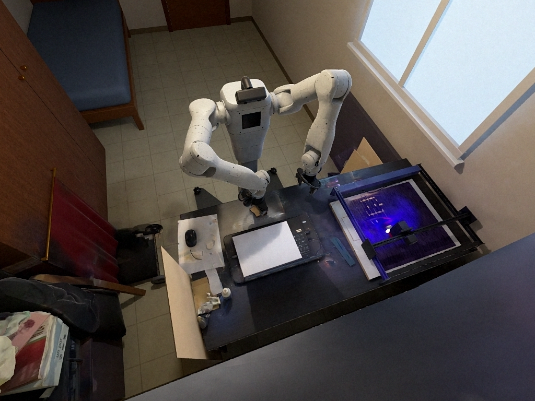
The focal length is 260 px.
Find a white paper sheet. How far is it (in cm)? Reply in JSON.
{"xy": [207, 225], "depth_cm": 140.1}
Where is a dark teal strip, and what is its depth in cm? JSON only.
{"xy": [349, 258], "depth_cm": 133.6}
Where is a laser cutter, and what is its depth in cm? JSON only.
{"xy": [398, 231], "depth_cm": 131.1}
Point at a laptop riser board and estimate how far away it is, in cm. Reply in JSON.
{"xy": [314, 242], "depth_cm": 135.8}
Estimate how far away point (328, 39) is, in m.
2.256
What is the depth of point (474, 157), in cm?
132.3
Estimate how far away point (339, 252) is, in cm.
135.7
